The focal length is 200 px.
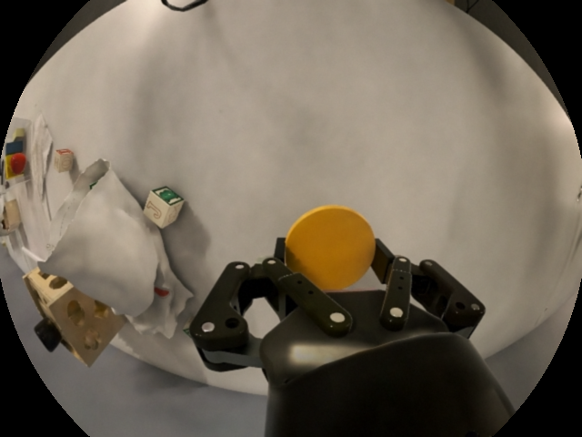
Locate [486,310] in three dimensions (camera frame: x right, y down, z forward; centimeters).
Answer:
(41.1, 19.4, 25.5)

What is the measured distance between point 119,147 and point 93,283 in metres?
0.172

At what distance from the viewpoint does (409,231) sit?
0.210 metres

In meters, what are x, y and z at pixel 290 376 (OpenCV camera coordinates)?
(0.000, 0.049, 0.051)

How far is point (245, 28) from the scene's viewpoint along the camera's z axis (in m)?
0.149

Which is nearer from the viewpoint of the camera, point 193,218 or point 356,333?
point 356,333

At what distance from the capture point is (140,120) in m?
0.180

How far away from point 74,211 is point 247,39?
0.289m

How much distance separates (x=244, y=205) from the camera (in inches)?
8.16

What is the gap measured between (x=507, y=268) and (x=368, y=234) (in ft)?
1.240

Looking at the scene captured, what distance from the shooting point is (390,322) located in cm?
6.6

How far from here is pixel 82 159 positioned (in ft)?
0.631

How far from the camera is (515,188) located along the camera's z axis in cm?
18.3

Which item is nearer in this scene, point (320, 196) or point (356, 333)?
point (356, 333)

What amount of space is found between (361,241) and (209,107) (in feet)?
0.629

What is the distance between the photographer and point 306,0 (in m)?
0.134

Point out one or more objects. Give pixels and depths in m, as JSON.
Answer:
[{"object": "white bag", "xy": [84, 252], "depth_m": 0.107}, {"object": "alphabet block", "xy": [66, 160], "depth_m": 0.177}]

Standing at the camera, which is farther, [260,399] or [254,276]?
[260,399]
